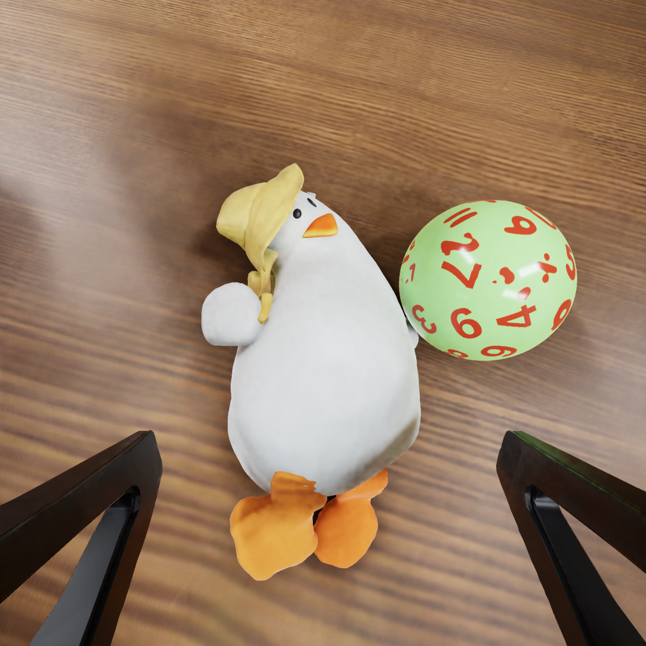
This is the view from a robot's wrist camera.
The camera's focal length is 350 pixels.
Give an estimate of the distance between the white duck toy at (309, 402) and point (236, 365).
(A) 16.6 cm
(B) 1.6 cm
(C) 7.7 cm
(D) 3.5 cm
(D)

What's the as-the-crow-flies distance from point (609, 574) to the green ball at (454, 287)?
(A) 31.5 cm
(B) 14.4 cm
(B)

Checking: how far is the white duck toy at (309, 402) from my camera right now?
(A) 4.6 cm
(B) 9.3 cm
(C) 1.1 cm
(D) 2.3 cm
(B)

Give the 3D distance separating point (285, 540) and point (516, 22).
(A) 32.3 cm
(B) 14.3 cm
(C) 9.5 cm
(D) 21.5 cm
(A)

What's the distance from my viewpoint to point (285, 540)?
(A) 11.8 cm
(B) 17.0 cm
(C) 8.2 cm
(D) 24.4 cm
(A)

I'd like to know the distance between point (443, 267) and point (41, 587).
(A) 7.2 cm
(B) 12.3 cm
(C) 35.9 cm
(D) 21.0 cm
(D)

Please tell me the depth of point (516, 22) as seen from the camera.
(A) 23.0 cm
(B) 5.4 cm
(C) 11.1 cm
(A)

